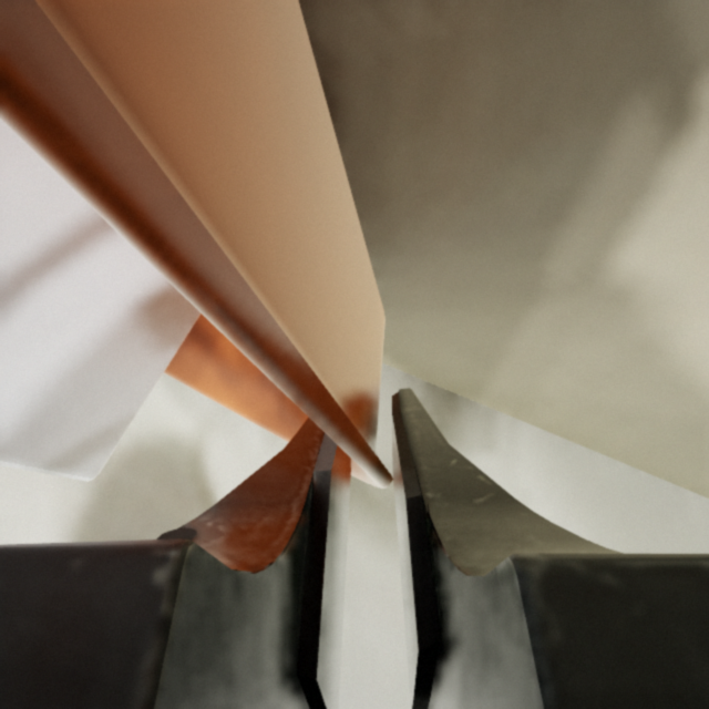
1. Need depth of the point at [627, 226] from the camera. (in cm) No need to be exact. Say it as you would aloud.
eleven centimetres
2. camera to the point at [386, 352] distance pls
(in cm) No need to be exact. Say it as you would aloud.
twenty-two centimetres
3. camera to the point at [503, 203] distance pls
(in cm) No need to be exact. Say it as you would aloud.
twelve centimetres
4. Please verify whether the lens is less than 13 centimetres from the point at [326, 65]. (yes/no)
yes
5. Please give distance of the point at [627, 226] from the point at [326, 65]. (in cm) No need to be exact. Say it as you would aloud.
six centimetres
